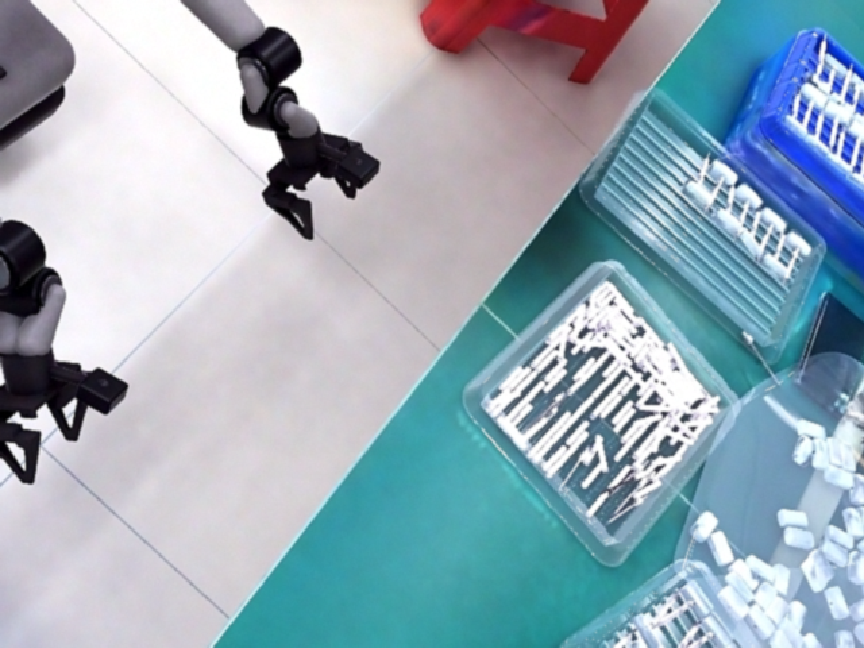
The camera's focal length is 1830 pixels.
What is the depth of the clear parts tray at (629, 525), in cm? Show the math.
Physical span ≈ 22.3 cm
Opposite edges: (529, 325), (681, 490)
Span in the image = √((681 − 529)² + (490 − 325)²) = 224 px
Distance = focal length × physical span / span in the image = 1830 × 22.3 / 224 = 182.2 cm
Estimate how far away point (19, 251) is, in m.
1.921
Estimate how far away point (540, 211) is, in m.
3.063
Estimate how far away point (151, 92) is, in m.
2.698
